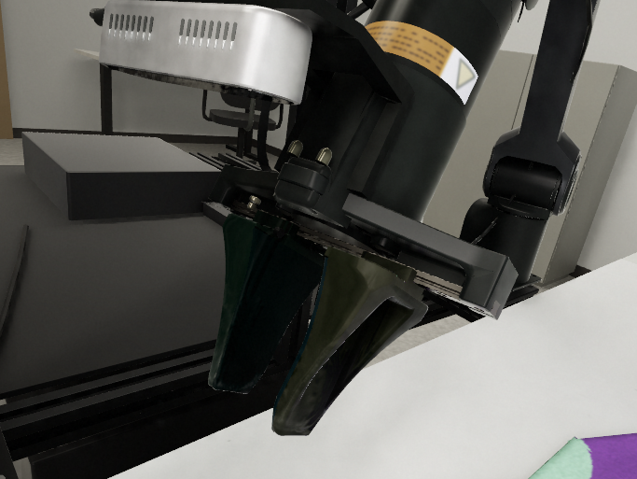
Looking through the camera, the spot at [61, 443] is about 379 millimetres away.
From the look of it, the spot at [412, 345] is 1942 millimetres from the camera.
From the look of it, the spot at [27, 285] is 533 millimetres from the camera.
Measured in 3D, the distance from the spot at [207, 245] to the spot at [412, 345] is 1406 millimetres.
Between the spot at [463, 393] and the spot at [27, 285], the distance is 449 millimetres.
The distance between the camera and the spot at [505, 267] comes out to 159 millimetres.
The 3D distance between the spot at [394, 477] and the spot at [505, 267] comes to 191 millimetres.
